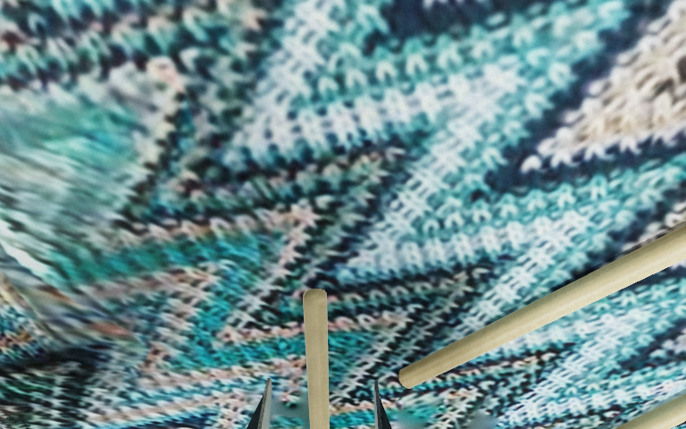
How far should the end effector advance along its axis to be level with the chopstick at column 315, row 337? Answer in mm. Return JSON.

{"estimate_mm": 15}

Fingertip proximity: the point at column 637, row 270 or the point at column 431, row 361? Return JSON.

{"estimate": "point at column 431, row 361"}

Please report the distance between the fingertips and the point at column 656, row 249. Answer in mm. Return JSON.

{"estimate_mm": 86}

